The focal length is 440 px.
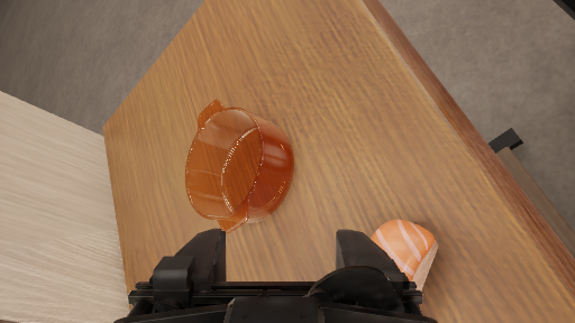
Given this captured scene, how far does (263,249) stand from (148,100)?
0.249 m

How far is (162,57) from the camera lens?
1.594 ft

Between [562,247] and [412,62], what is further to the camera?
[412,62]

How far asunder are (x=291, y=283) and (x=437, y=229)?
11.9 cm

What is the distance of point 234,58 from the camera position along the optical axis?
399 millimetres

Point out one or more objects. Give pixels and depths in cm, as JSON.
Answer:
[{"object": "orange container", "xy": [251, 165], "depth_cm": 35.1}]

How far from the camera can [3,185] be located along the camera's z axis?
41.0 centimetres

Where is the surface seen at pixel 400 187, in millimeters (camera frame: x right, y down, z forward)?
(68, 16, 264)

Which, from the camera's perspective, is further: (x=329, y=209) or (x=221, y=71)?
(x=221, y=71)

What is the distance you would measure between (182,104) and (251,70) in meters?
0.097

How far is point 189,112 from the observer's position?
42.8cm

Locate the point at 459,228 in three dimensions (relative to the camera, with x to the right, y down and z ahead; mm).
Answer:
(93, 36, 236)

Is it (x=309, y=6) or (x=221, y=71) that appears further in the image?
(x=221, y=71)

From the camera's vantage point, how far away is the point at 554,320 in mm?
200

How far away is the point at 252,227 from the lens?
1.111ft

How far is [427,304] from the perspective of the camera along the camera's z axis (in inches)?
9.39

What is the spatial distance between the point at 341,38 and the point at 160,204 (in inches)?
9.35

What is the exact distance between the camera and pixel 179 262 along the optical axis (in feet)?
0.499
